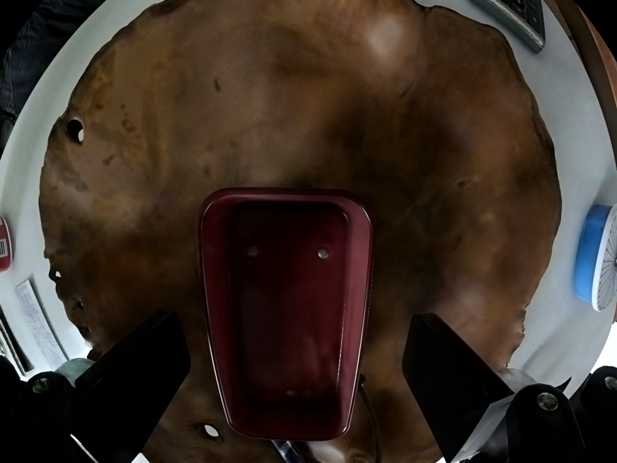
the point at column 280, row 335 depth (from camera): 3 in
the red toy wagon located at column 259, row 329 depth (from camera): 3 in
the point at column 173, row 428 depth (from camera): 4 in
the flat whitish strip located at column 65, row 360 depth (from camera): 5 in
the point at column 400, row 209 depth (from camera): 4 in
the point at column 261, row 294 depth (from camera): 3 in
